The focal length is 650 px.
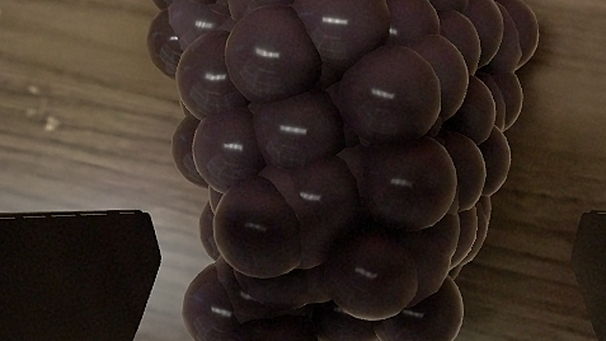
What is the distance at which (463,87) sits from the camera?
126 mm

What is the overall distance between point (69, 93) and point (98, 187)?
26 millimetres

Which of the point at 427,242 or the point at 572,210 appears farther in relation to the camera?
the point at 572,210

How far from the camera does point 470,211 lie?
13.5 centimetres

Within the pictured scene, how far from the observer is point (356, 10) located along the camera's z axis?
4.61 inches

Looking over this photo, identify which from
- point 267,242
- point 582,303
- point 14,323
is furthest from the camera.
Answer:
point 582,303

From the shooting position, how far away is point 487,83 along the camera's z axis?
0.479 ft

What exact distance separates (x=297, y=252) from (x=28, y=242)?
55 mm

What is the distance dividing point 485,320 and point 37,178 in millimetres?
121

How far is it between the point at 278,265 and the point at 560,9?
10.6 centimetres

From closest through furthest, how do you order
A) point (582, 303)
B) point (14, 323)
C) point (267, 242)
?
point (14, 323), point (267, 242), point (582, 303)

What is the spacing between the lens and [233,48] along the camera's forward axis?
0.397ft

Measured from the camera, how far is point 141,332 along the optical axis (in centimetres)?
17.2

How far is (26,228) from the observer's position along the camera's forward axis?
7.6 cm

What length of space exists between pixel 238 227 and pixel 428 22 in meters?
0.054

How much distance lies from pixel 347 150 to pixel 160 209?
0.221ft

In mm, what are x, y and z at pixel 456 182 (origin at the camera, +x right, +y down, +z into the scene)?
(30, 2, 124)

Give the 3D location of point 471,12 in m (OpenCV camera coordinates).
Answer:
(0.037, -0.034, 0.137)

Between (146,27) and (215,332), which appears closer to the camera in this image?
(215,332)

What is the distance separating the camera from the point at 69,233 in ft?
0.281

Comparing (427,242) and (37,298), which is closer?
(37,298)

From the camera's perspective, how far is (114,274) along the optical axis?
10.0 centimetres

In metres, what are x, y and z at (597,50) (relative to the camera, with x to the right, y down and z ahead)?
(0.079, -0.032, 0.167)
